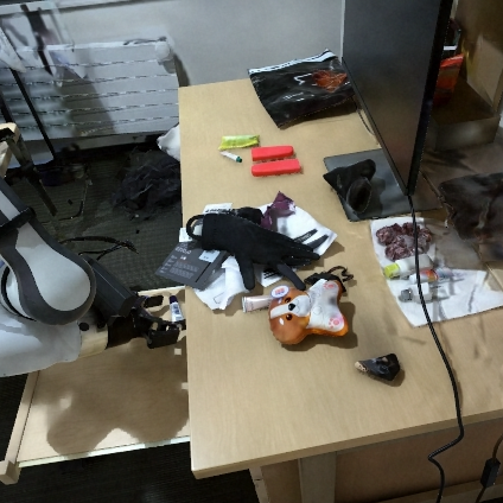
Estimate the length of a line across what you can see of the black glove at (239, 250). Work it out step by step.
True size ≈ 24.9 cm
Edges: (186, 226), (298, 277)
Apparent size = √((298 − 186)² + (277 − 226)²) = 123 px
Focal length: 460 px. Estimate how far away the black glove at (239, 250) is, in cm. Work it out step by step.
Depth = focal length × true size ÷ apparent size = 460 × 24.9 ÷ 123 = 93.1 cm
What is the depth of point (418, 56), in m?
0.642
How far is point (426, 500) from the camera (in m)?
1.030
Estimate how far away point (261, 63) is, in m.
2.443
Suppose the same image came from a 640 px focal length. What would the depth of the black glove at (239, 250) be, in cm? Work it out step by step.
Depth = focal length × true size ÷ apparent size = 640 × 24.9 ÷ 123 = 129.6 cm
